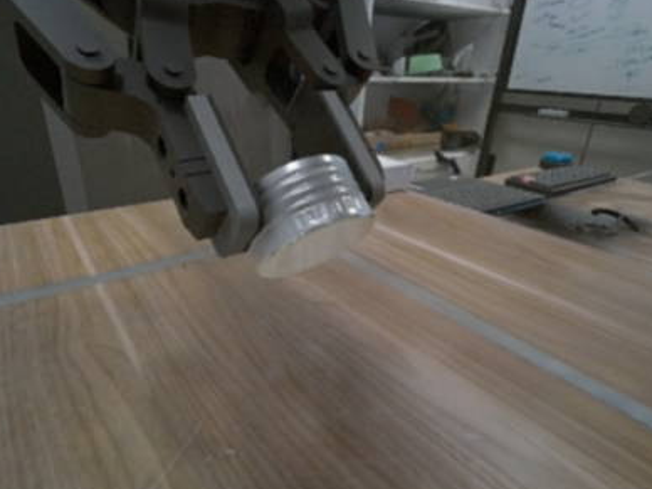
Operator: Estimate the distance between the camera and the short silvery cylinder @ [303, 222].
(A) 9.7 centimetres (B) 16.2 centimetres
Robot: (A)
Operator: Going by depth from the camera, is the point at [153, 358] the nearer one relative to the point at [143, 185]?
(A) Yes (B) No
Robot: (A)
Operator: Work out which of the point at [115, 251] and the point at [291, 46] is closer to the camera.
(A) the point at [115, 251] (B) the point at [291, 46]
Robot: (B)
Operator: depth of the point at [605, 271]
(A) 24.8 centimetres (B) 46.3 centimetres
Robot: (B)
Operator: Pick the nearer of the point at [22, 412] and the point at [347, 289].
(A) the point at [22, 412] (B) the point at [347, 289]
Robot: (A)
Operator: What's the as-the-crow-flies distance from the point at [347, 289] to the short silvery cylinder @ [303, 222]?
(A) 30.3 centimetres (B) 70.2 centimetres (C) 19.9 centimetres (D) 46.1 centimetres
Robot: (A)
Operator: How far from the point at [153, 358] is the point at [22, 412]?
(A) 8.2 centimetres (B) 12.9 centimetres
Robot: (A)
